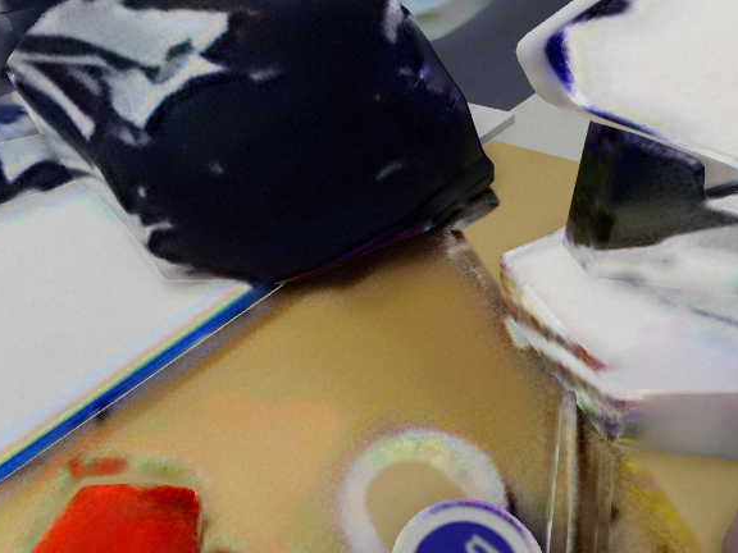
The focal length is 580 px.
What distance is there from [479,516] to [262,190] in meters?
0.263

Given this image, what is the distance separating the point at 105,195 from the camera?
1.745 feet

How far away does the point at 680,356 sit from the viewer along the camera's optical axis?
0.861 feet

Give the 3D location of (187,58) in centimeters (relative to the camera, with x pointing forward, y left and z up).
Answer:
(44.3, 13.8, 16.7)

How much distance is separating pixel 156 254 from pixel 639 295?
32.8 centimetres

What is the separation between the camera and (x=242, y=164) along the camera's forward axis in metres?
0.407

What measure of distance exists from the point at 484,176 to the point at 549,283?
17.4 cm

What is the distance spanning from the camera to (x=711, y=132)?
0.675 ft

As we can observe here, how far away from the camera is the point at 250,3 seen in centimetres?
48.4

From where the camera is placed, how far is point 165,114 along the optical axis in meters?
0.433

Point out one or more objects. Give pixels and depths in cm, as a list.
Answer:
- brownish vertical strip [602, 503]: 26.2 cm
- thin brownish strip [564, 487]: 26.9 cm

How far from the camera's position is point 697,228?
0.264 metres

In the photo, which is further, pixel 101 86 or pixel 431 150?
pixel 101 86

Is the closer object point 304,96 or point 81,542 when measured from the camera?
point 81,542

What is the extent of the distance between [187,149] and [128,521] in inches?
9.82

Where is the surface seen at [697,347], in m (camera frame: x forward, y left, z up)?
(0.263, -0.150, -0.032)

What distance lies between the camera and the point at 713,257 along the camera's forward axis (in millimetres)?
269

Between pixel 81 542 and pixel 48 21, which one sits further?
pixel 48 21
